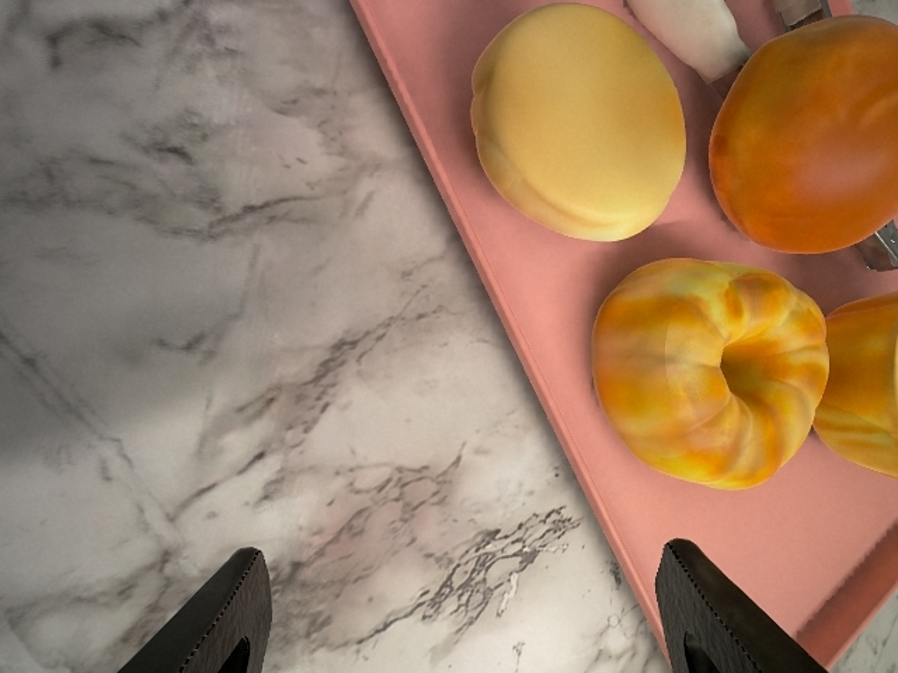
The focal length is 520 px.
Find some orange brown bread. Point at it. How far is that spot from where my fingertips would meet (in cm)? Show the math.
Where the fingertips would meet: pixel (462, 564), depth ~ 9.8 cm
Orange brown bread: pixel (825, 91), depth ~ 19.4 cm
Forward = object depth - fingertip depth = 19.4 - 9.8 = 9.6 cm
Right of the fingertips ~ 13.7 cm
Down from the fingertips ~ -13.3 cm
Total distance = sqrt(forward**2 + right**2 + down**2) = sqrt(9.6**2 + 13.7**2 + (-13.3)**2) = 21.4 cm
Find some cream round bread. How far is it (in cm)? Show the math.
Position in the image: (566, 66)
Edges: (471, 121), (684, 121)
Apparent size = 684 - 471 = 213 px
Actual size ~ 7.3 cm
Distance from the camera = focal length * actual size / apparent size = 520 * 7.3 / 213 = 17.8 cm
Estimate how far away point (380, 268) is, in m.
0.186
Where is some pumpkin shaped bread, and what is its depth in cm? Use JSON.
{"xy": [714, 412], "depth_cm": 18.4}
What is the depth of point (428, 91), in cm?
19.5
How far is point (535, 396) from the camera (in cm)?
20.4
